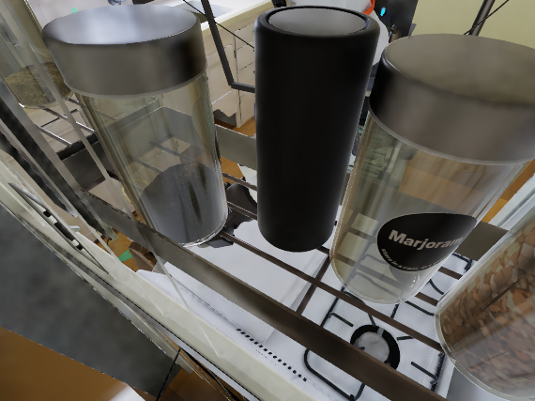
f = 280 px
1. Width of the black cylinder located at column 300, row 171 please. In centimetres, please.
The width of the black cylinder located at column 300, row 171 is 3.5cm.
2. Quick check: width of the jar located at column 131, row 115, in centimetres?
The true width of the jar located at column 131, row 115 is 4.1cm.
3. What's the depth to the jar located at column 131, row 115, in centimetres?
From the viewpoint of this photo, the jar located at column 131, row 115 is 8.4cm away.
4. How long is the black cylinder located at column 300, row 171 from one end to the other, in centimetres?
The estimate for the length of the black cylinder located at column 300, row 171 is 9.2cm.
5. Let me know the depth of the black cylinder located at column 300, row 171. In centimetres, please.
Measured from the camera, the black cylinder located at column 300, row 171 is 10.0cm away.
